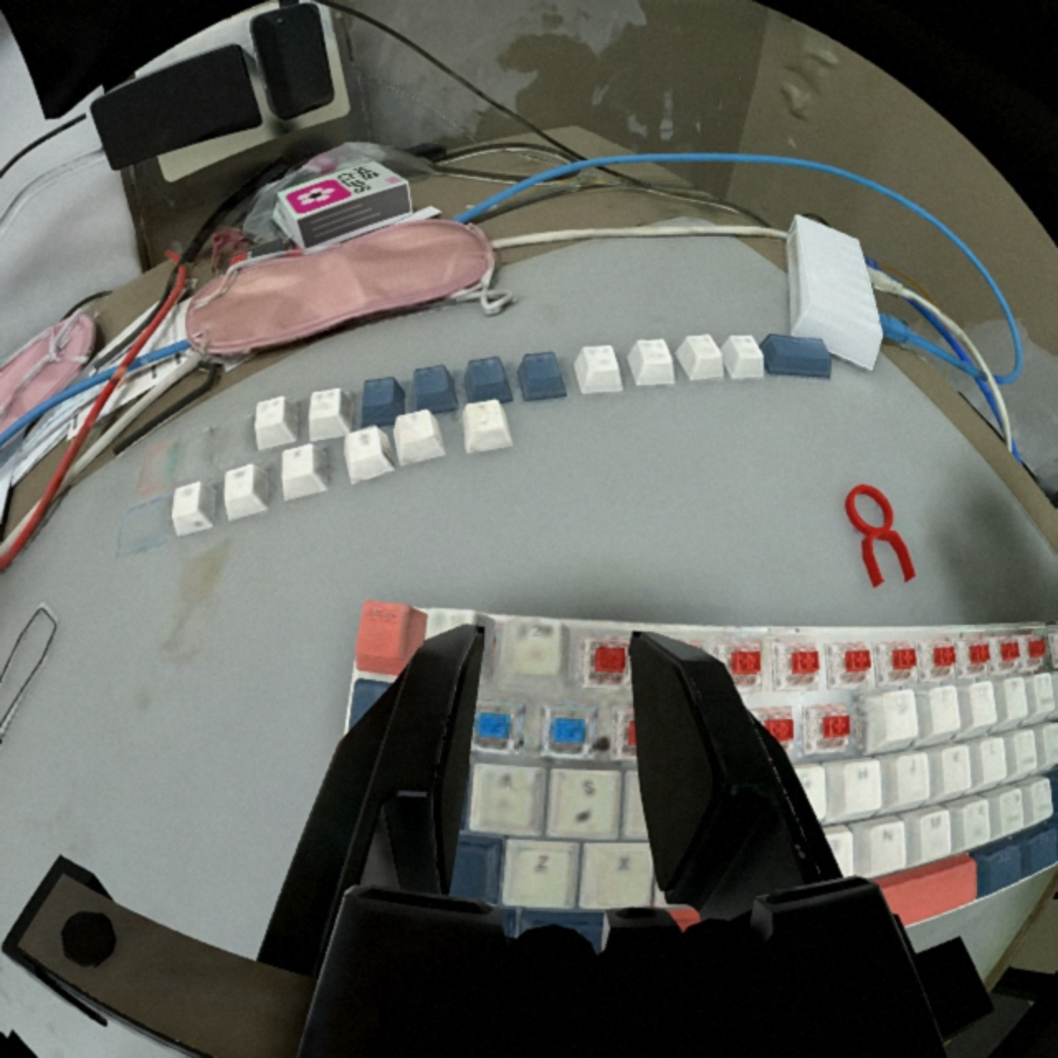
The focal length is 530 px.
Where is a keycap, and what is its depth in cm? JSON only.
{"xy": [548, 643], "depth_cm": 12.8}
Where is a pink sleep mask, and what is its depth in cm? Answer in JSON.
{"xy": [359, 291], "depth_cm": 23.2}
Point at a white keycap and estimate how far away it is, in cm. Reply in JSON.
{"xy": [374, 450], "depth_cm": 18.6}
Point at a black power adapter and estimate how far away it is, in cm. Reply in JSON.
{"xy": [271, 35], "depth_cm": 16.9}
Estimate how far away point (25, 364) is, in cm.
21.7
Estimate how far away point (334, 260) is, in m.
0.25
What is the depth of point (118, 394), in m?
0.21
